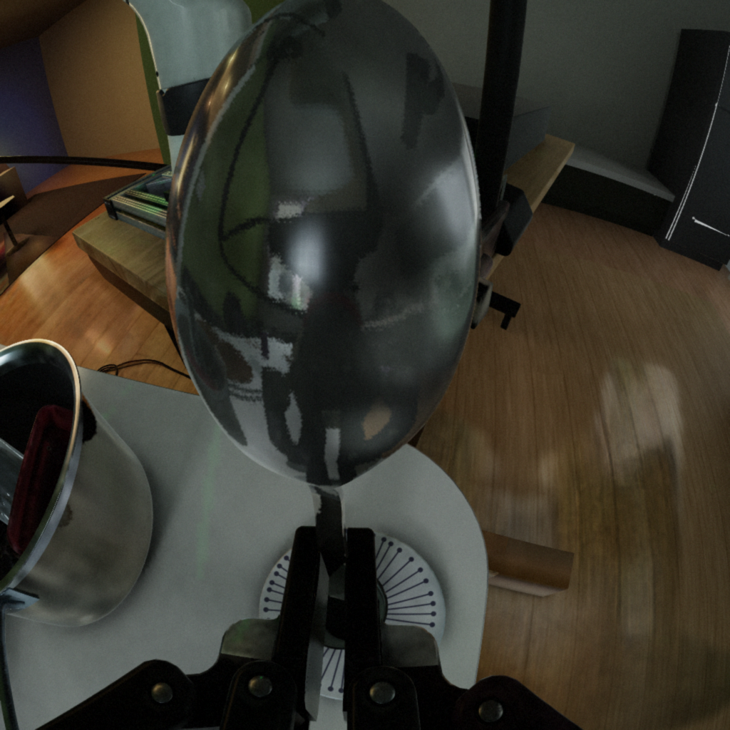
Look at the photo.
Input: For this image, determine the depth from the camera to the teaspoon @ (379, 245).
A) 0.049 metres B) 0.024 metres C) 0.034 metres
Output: B
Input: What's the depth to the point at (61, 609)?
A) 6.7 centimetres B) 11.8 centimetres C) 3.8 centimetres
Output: B
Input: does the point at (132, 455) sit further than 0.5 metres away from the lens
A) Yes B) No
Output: B
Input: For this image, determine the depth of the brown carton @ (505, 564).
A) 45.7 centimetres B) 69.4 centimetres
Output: B
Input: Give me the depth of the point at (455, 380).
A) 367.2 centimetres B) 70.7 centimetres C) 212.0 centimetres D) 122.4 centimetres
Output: D
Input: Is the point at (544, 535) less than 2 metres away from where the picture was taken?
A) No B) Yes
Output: B
